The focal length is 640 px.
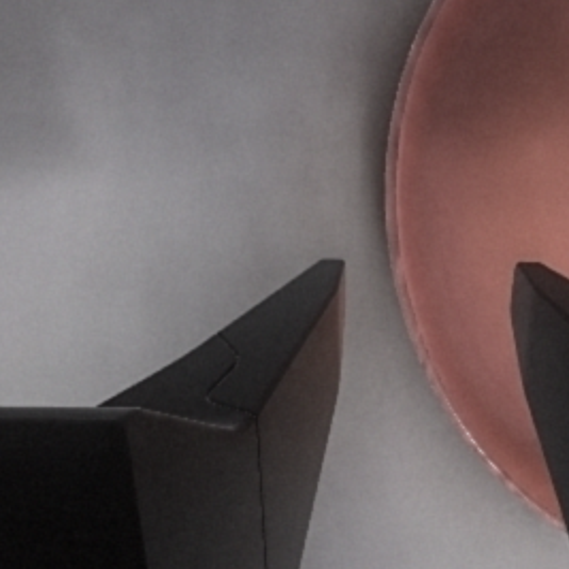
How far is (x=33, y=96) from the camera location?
6.75 inches

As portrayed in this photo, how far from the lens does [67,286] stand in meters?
0.175

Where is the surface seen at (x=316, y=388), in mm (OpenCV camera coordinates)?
(5, 13, 86)

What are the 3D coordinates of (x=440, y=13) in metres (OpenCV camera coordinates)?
(0.039, -0.068, 0.148)

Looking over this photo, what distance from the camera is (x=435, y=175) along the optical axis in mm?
169

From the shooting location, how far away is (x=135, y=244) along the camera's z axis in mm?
175

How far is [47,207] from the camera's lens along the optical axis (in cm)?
17.4

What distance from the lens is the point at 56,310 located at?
0.176m

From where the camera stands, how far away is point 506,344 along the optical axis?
0.176 meters

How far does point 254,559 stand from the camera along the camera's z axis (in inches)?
2.61

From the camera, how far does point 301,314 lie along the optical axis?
84mm

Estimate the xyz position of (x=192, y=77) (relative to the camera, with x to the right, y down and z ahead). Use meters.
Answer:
(-0.023, -0.056, 0.172)
